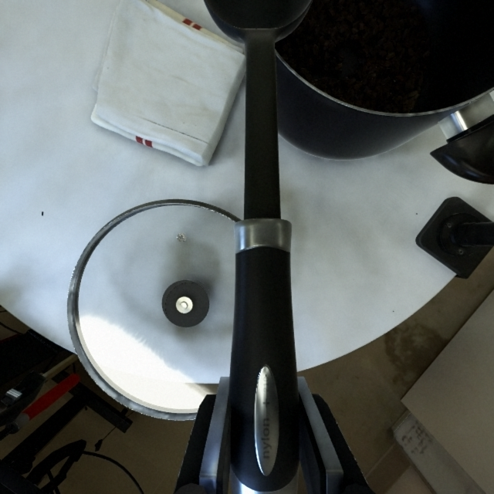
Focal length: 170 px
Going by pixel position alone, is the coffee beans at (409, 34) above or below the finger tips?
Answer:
above
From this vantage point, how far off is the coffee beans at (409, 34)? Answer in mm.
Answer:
213mm
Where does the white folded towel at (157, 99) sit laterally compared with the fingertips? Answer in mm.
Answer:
left: 117mm
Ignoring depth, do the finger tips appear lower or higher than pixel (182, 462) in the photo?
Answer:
higher
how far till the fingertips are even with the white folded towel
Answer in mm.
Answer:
137mm
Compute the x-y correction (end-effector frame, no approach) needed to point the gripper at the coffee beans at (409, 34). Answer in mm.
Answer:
right: 193mm / up: 329mm
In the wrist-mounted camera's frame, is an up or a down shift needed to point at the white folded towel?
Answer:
up
